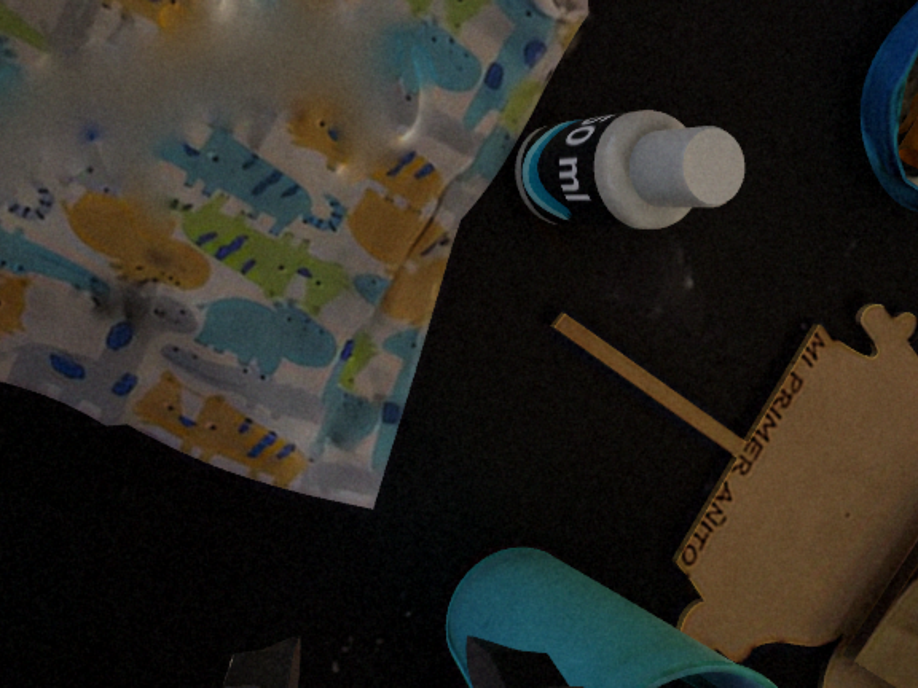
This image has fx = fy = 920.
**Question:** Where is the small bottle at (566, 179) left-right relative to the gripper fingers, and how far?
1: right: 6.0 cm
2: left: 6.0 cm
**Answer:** 1

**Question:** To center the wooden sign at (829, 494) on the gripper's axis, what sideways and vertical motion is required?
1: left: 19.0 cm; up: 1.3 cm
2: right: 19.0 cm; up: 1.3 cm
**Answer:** 2

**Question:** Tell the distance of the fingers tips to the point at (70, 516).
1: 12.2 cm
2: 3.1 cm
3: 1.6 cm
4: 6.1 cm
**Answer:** 1

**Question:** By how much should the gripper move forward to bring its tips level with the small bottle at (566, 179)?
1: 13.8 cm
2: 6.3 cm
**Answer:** 2

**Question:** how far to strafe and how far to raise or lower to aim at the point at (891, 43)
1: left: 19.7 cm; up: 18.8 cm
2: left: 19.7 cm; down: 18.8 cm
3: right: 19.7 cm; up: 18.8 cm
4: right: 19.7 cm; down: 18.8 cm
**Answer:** 3

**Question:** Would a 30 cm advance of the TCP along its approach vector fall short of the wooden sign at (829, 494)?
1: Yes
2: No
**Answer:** 2

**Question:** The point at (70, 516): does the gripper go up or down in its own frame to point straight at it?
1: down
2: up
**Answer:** 2

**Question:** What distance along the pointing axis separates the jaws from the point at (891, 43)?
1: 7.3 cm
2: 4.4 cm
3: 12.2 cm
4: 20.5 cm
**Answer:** 3

